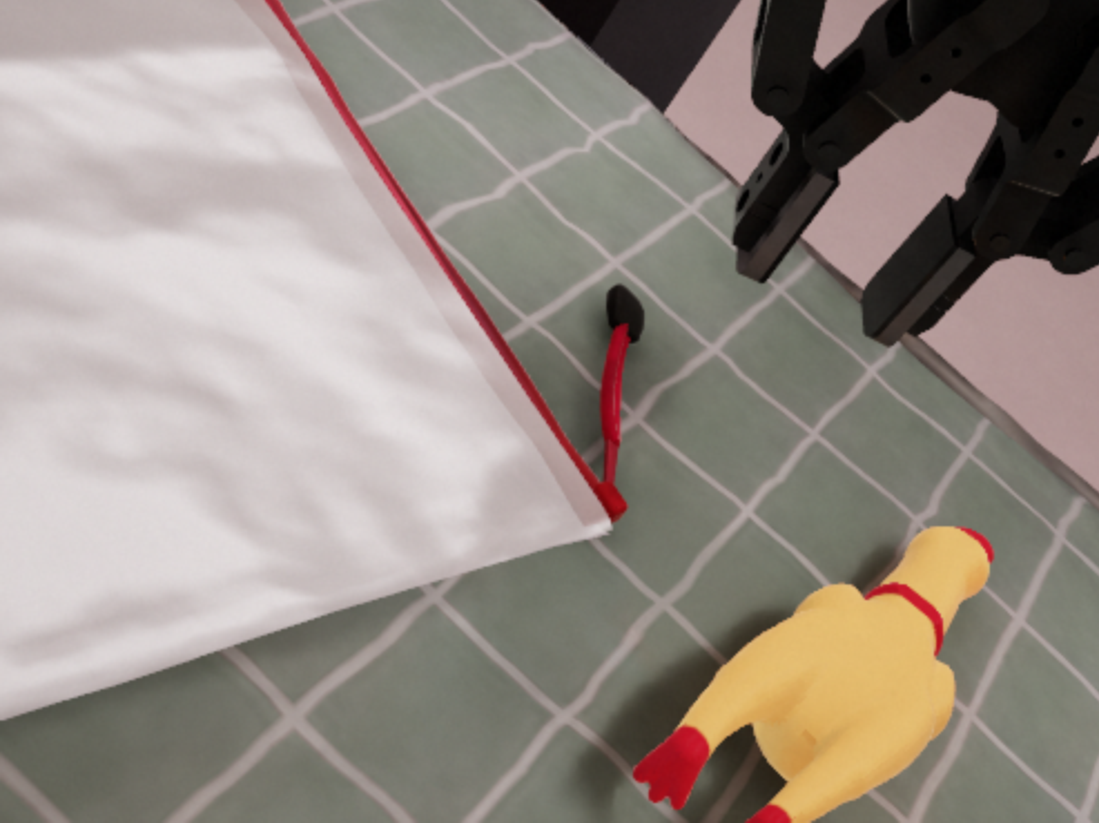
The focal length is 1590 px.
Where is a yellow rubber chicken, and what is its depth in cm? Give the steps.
Location: (883, 690)
Opposite edges: (780, 622), (898, 771)
Apparent size = sqrt((898 - 780)^2 + (771 - 622)^2) = 190 px
True size ≈ 4.1 cm
Distance from the camera = focal length * true size / apparent size = 1590 * 4.1 / 190 = 34.3 cm
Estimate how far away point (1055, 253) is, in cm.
38.6
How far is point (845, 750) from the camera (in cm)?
33.7
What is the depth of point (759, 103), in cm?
36.3
